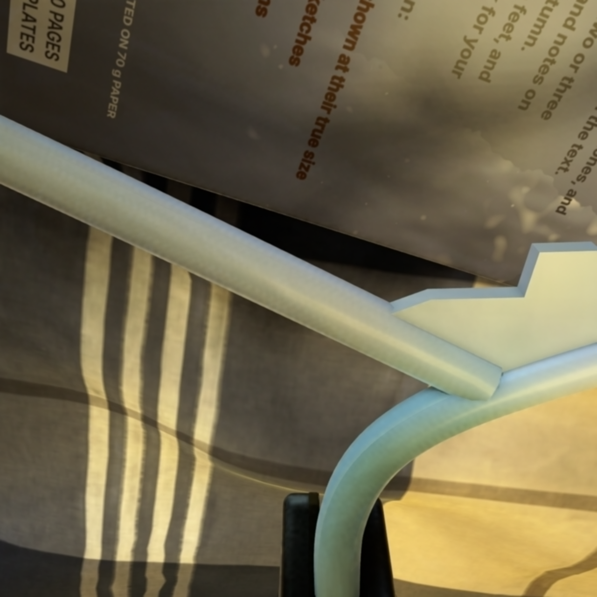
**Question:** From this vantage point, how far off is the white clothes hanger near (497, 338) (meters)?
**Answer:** 0.071 meters

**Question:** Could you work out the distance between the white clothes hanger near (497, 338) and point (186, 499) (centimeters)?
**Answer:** 16.4 centimeters

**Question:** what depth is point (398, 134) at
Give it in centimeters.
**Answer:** 10.5 centimeters

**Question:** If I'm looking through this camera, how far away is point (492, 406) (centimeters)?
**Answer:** 7.2 centimeters

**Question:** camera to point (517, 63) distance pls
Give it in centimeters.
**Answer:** 9.9 centimeters

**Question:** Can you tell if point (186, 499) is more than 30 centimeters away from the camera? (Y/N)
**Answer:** N

